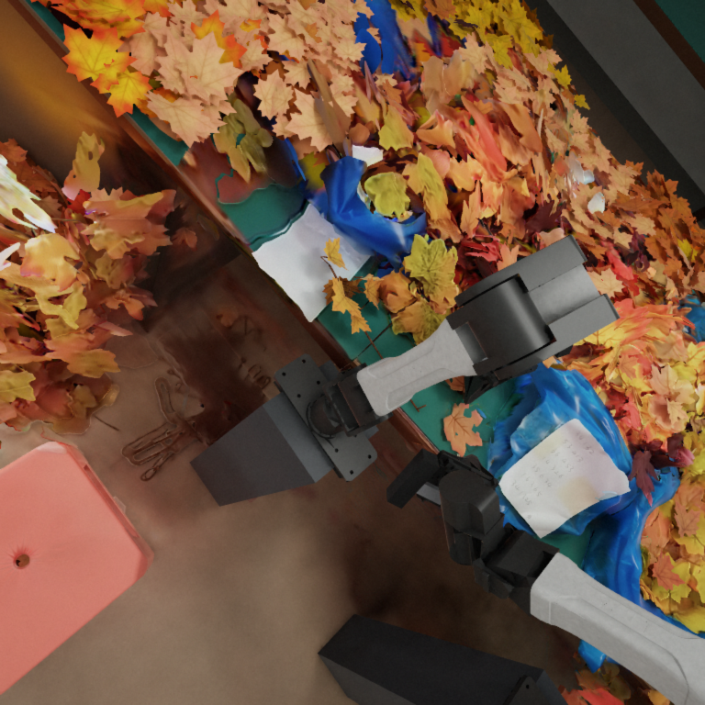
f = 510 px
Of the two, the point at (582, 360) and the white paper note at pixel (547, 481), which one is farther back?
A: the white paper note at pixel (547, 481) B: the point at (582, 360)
B
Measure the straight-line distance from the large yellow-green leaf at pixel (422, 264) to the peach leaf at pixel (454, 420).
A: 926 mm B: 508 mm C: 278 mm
C
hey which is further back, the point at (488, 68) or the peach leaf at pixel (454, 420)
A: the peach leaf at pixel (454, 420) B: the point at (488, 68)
B
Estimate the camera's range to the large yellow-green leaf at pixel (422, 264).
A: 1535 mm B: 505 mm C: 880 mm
C
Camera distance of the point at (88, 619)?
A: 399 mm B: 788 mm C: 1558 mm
B
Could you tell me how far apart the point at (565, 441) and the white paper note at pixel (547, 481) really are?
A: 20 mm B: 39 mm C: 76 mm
C
